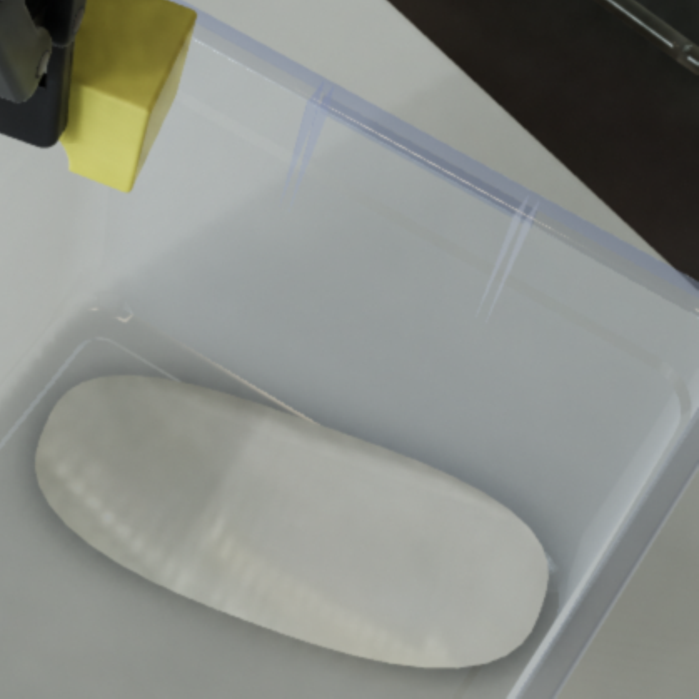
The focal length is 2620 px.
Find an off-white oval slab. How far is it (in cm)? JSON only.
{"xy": [331, 549], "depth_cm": 72.7}
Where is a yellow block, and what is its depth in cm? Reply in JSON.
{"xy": [134, 37], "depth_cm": 53.5}
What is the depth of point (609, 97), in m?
1.241
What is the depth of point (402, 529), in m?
0.729
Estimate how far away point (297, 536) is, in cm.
72.9
